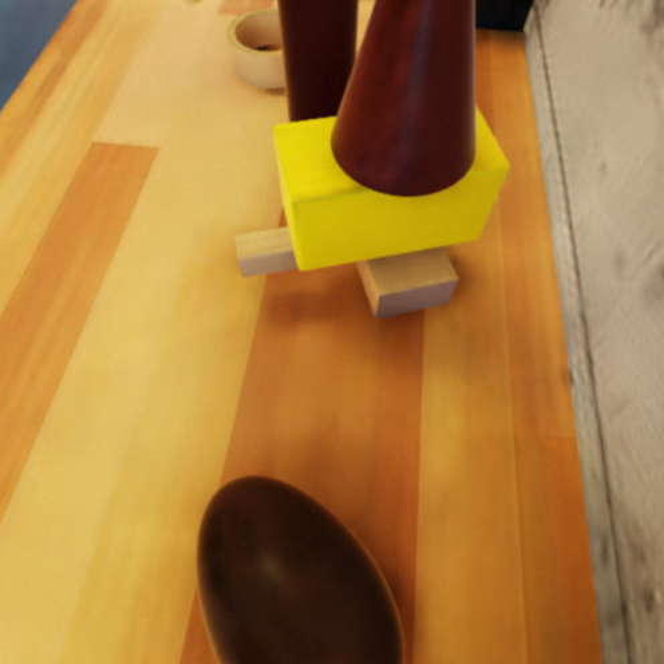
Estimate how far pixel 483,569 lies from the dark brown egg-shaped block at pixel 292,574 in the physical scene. 6.4 cm
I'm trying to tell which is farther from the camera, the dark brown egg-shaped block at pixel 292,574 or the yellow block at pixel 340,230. the yellow block
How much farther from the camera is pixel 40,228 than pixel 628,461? 7.0 cm
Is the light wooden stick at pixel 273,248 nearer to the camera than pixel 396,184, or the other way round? pixel 396,184
